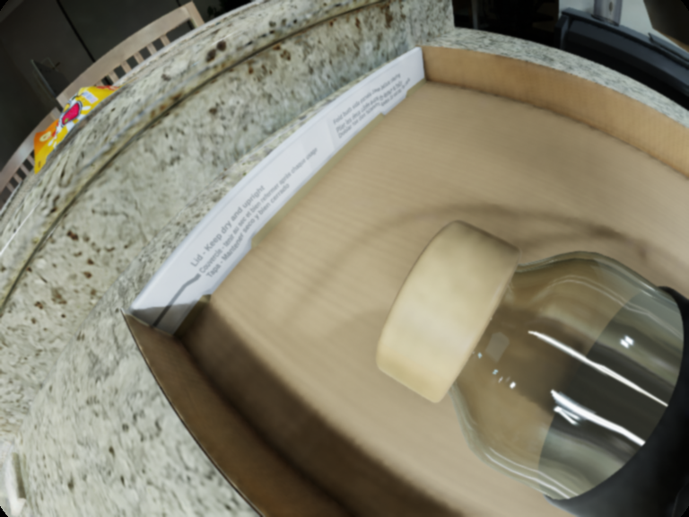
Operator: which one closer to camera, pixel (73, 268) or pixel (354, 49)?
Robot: Pixel (73, 268)
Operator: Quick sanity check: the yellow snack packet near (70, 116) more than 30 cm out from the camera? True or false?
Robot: False
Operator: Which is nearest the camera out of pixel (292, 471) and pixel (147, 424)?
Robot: Pixel (292, 471)
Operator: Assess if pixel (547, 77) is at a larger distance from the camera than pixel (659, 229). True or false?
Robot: True
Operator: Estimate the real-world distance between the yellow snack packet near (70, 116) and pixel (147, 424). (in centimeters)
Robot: Approx. 23.3 cm
